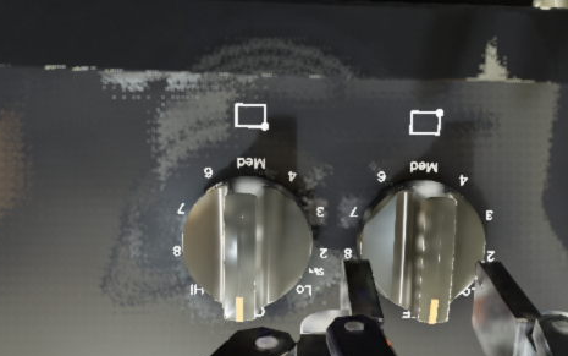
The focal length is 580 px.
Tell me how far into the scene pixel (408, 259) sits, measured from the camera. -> Close to 9.0 inches.
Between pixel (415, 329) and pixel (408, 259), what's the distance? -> Around 1.6 inches.
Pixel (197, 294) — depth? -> Somewhere near 9.9 inches.
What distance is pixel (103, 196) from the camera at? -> Roughly 9.8 inches.
